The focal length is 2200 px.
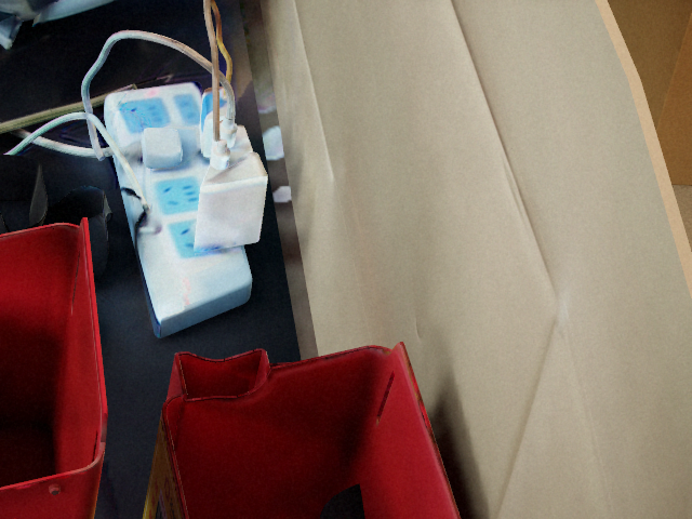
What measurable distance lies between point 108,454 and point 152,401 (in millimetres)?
53

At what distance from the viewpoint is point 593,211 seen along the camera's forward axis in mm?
879

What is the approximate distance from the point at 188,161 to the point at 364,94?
11.01 inches

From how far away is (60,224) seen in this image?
3.396 ft

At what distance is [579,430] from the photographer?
891mm

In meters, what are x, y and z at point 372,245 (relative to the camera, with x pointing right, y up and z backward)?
(0.015, 0.008, -1.278)

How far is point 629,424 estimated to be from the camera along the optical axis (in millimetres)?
820

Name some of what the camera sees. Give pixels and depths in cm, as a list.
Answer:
- tall white usb charger (224, 216): 146.0 cm
- white plug (161, 146): 152.5 cm
- white cables (67, 117): 152.6 cm

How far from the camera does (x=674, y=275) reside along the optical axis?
769 millimetres

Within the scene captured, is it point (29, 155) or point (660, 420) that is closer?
point (660, 420)

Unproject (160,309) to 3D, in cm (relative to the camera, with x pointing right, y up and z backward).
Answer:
(-12.1, -3.3, -143.8)

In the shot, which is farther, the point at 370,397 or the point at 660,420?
the point at 370,397

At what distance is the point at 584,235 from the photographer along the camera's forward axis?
0.891m

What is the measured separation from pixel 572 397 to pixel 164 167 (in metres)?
0.677

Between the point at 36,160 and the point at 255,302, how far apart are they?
0.183 meters

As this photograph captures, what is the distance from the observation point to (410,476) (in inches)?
42.52

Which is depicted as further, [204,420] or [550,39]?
[204,420]

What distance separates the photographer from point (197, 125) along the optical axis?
1569 mm
